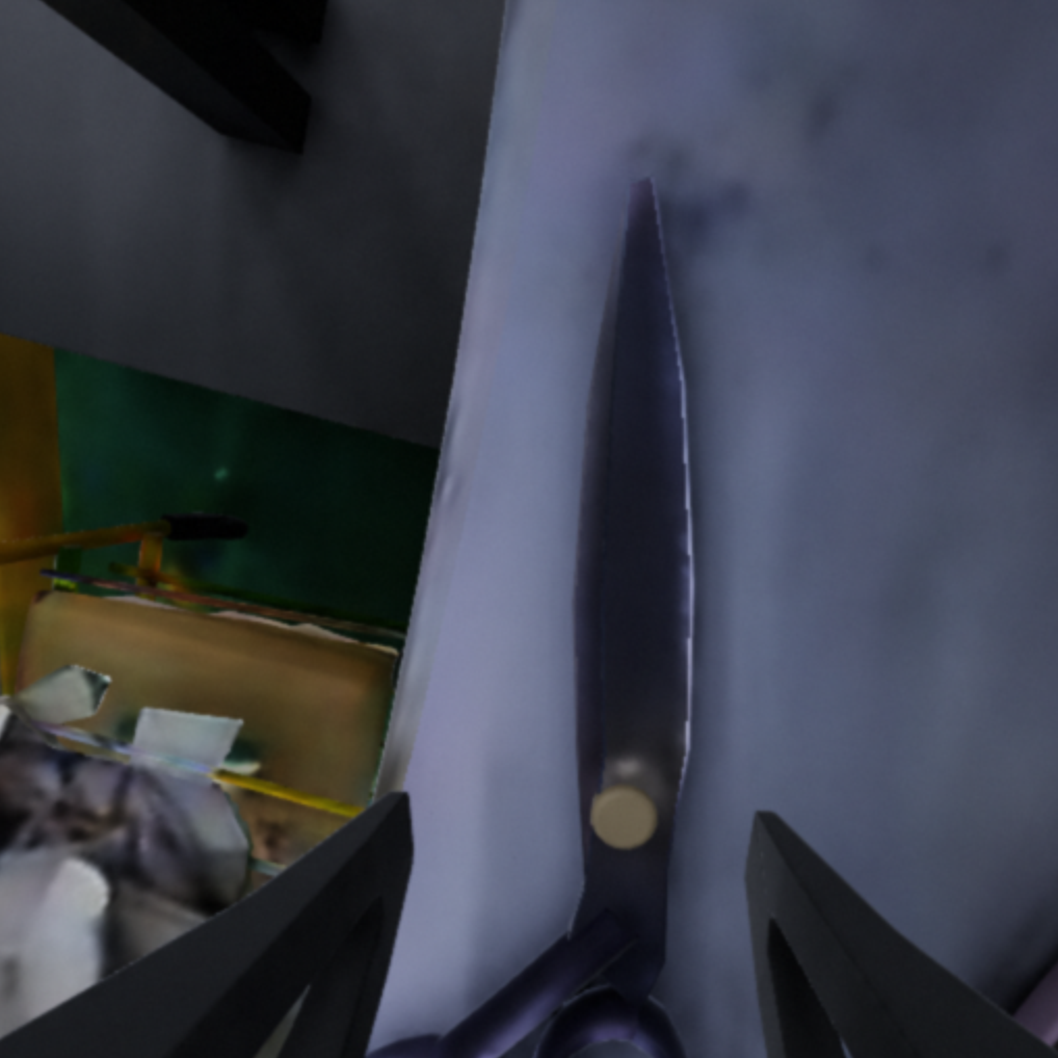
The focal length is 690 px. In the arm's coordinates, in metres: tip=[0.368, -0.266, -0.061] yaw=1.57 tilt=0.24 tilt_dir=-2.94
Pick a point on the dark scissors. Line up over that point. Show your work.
Dark scissors: at (620, 684)
Spot straight below the gripper: (591, 764)
Offset right in the picture ≈ 0.005 m
Offset up in the picture ≈ 0.017 m
Picture right, in the arm's axes = (cos(yaw), sin(yaw)) = (cos(1.57), sin(1.57)) = (0.001, 1.000)
Picture up, in the arm's axes = (-sin(yaw), cos(yaw)) = (-1.000, 0.001)
Move = offset right × picture right + offset up × picture up = 0.005 × (0.001, 1.000) + 0.017 × (-1.000, 0.001) = (-0.017, 0.005) m
New position = tip + move = (0.368, -0.266) + (-0.017, 0.005) = (0.351, -0.261) m
Distance to move = √((-0.017)² + 0.005²) = 0.018 m
Lined up before moving (within 0.02 m)? 0.018 < 0.02, so yes
